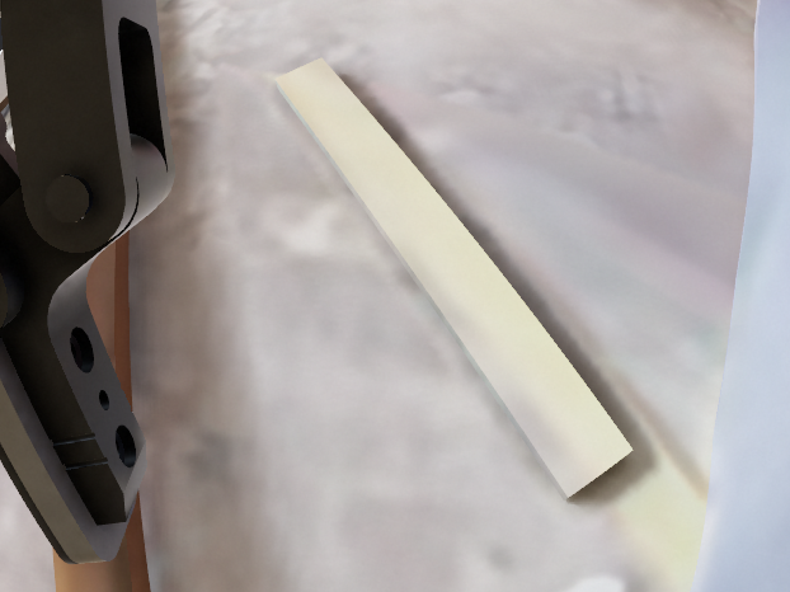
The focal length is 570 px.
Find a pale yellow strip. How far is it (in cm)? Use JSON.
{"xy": [562, 416], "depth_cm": 13.5}
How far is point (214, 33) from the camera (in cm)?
26.0
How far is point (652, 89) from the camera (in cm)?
19.8
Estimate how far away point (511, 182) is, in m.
0.185
